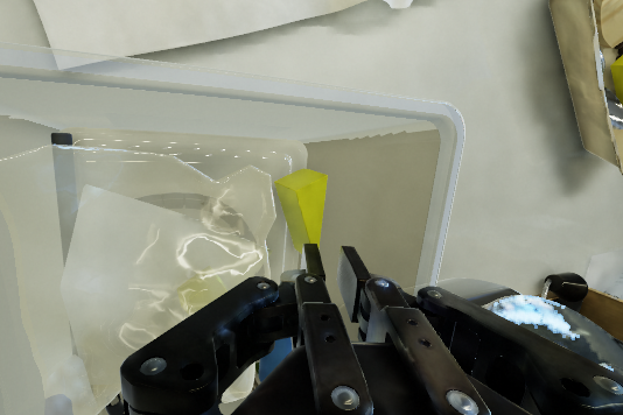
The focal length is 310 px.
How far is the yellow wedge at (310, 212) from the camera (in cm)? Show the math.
Actual span ≈ 5.2 cm
Edges: (298, 170), (319, 240)
Apparent span = √((319 − 298)² + (240 − 170)²) = 73 px
Distance from the camera = focal length × actual span ÷ apparent span = 310 × 5.2 ÷ 73 = 22.1 cm
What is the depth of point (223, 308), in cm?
10.1
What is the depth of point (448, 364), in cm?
7.8
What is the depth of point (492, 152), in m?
0.312
